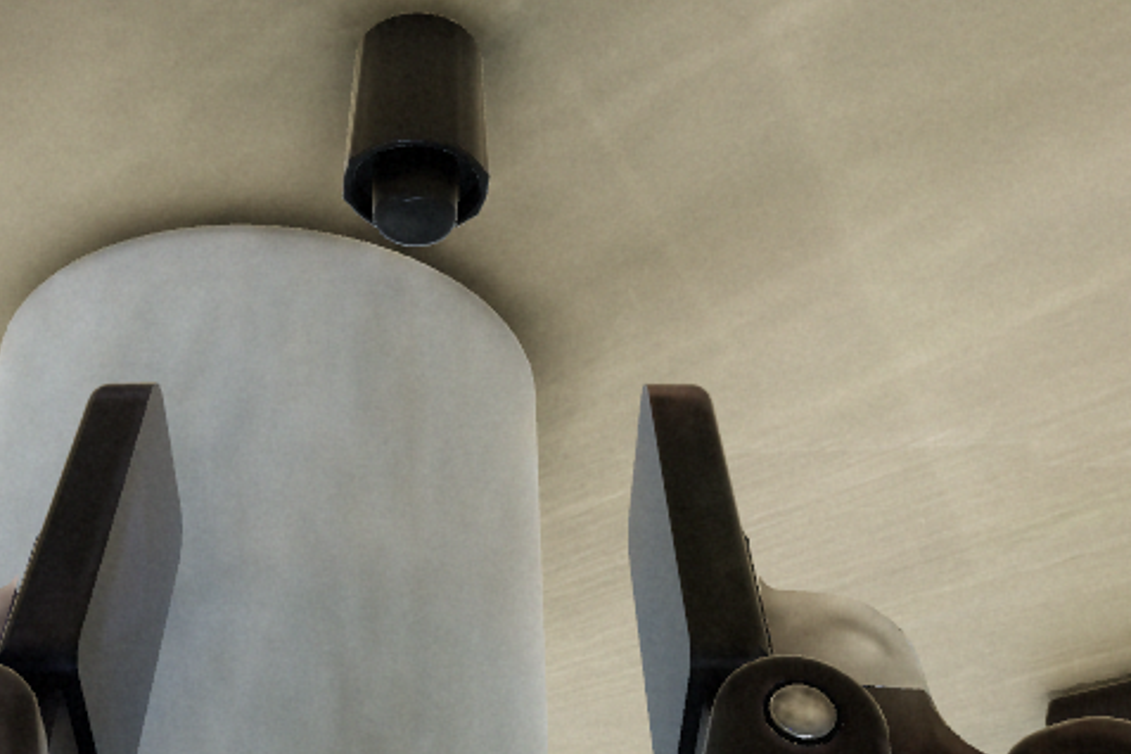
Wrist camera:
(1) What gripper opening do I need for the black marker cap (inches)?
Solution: 0.7
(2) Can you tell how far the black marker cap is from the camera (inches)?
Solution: 6.3
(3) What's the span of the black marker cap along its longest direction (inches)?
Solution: 1.2
